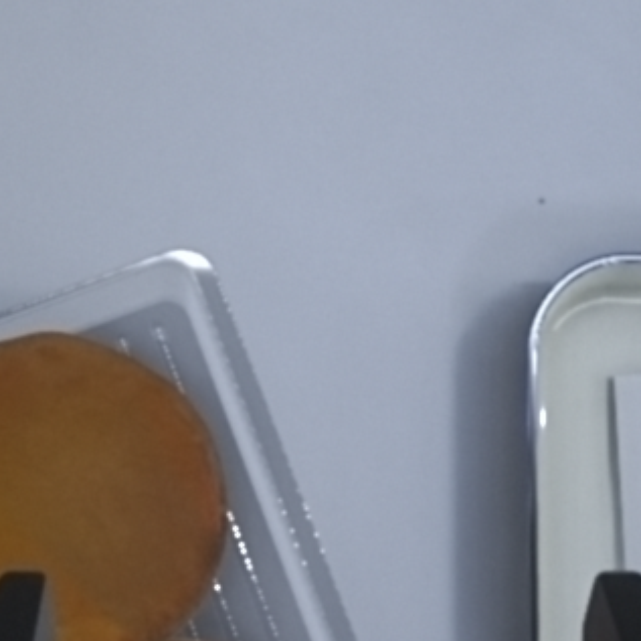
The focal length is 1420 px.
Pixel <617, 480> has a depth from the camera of 0.435 metres.
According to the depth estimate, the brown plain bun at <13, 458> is 0.381 metres from the camera.
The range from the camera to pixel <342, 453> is 0.432 metres.
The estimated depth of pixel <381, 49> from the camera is 0.448 metres.
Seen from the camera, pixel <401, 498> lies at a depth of 0.432 metres.
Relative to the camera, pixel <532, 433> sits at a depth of 0.407 metres.
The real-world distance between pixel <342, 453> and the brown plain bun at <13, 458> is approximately 0.103 metres.
